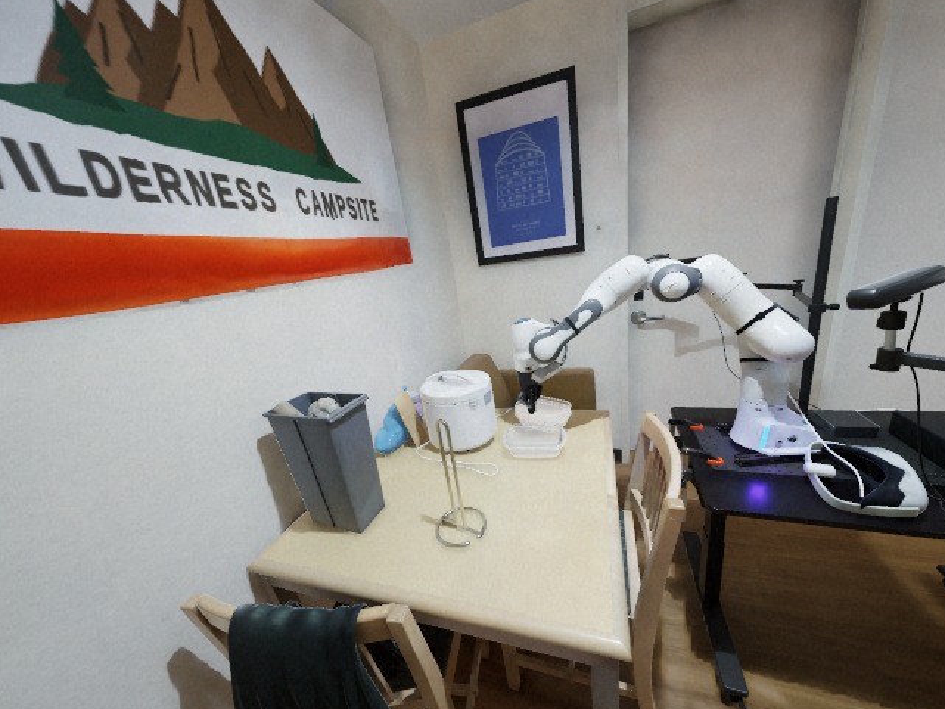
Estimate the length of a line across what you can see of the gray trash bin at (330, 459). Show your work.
Actual size ≈ 41.0 cm
Edge pixels: (308, 392), (370, 523)
Apparent size = √((370 - 308)² + (523 - 392)²) = 145 px
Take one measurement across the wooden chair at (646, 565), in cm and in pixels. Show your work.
Actual size ≈ 78.5 cm
Edge pixels: (635, 698), (659, 420)
Apparent size = √((659 - 635)² + (698 - 420)²) = 279 px
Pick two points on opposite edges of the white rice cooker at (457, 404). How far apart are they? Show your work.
Actual size ≈ 28.3 cm
Edge pixels: (453, 371), (464, 450)
Apparent size = √((464 - 453)² + (450 - 371)²) = 80 px
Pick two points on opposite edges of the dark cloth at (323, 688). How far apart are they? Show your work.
Actual size ≈ 26.6 cm
Edge pixels: (233, 695), (375, 685)
Apparent size = √((375 - 233)² + (695 - 685)²) = 142 px
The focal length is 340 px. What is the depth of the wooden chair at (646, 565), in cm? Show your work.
Distance = focal length × actual size / apparent size = 340 × 78.5 / 279 = 95.7 cm
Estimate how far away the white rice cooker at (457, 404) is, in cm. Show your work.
Distance = focal length × actual size / apparent size = 340 × 28.3 / 80 = 120.3 cm
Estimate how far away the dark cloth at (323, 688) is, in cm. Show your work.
Distance = focal length × actual size / apparent size = 340 × 26.6 / 142 = 63.7 cm
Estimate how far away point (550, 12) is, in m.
1.61
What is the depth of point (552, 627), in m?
0.62
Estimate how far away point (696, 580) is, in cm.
136.3
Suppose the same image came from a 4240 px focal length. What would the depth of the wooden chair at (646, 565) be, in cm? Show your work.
Distance = focal length × actual size / apparent size = 4240 × 78.5 / 279 = 1193.0 cm
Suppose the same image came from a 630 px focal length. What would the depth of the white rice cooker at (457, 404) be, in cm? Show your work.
Distance = focal length × actual size / apparent size = 630 × 28.3 / 80 = 222.9 cm
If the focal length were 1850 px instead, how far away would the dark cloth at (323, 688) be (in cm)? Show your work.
Distance = focal length × actual size / apparent size = 1850 × 26.6 / 142 = 346.5 cm
